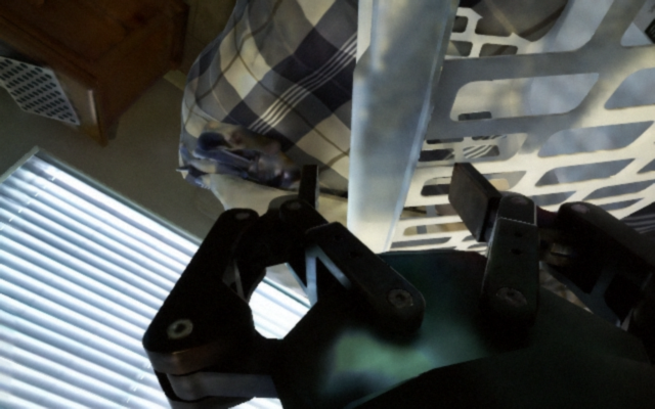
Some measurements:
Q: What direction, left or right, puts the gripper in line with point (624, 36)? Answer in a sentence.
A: Horizontally, point (624, 36) is offset from the gripper to the right.
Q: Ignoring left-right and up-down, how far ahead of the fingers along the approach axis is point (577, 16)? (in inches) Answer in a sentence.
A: For the fingertips to be even with point (577, 16), the arm must advance 10.8 inches.
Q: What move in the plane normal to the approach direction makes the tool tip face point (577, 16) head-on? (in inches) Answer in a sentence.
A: The sideways and vertical offset from the gripper's axis to point (577, 16) is 10.1 inches right and 2.6 inches up.
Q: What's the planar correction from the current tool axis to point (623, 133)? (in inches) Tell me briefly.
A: Move 9.7 inches right and 1.0 inches down.
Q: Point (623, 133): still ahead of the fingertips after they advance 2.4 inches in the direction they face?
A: Yes.
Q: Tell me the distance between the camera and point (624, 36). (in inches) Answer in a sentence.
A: Seen from the camera, point (624, 36) lies at a depth of 12.4 inches.
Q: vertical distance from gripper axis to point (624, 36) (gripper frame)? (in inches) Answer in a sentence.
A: The vertical component of point (624, 36)'s offset from the gripper axis, in the wrist image, is 2.0 inches up.
